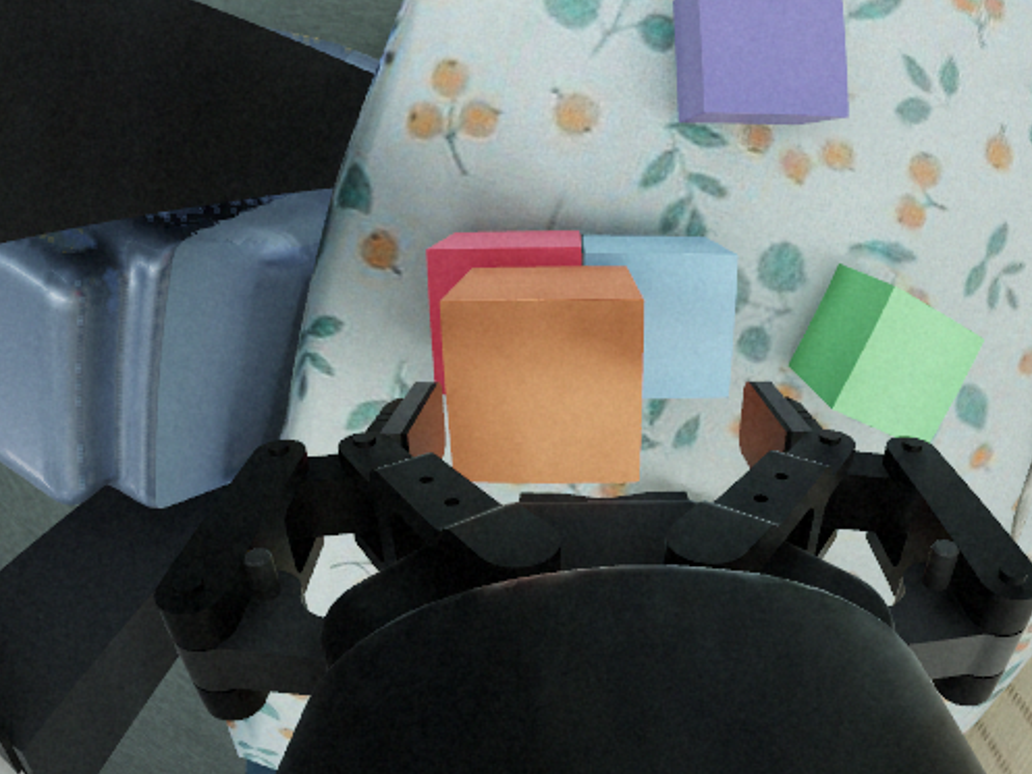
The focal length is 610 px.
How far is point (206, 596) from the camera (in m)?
0.070
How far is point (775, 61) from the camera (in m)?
0.250
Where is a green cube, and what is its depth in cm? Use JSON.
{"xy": [864, 320], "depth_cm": 29.0}
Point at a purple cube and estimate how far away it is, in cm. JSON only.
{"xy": [748, 13], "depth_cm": 24.5}
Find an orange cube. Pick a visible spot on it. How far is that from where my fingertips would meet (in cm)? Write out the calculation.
Where the fingertips would meet: at (593, 407), depth ≈ 17.5 cm
Orange cube: at (578, 416), depth ≈ 21.5 cm
Ahead = object depth - fingertip depth = 21.5 - 17.5 = 4.0 cm
Right of the fingertips ≈ -0.4 cm
Down from the fingertips ≈ 0.9 cm
Distance = √(ahead² + right² + down²) = √(4.0² + (-0.4)² + 0.9²) = 4.1 cm
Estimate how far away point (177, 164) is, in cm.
34.3
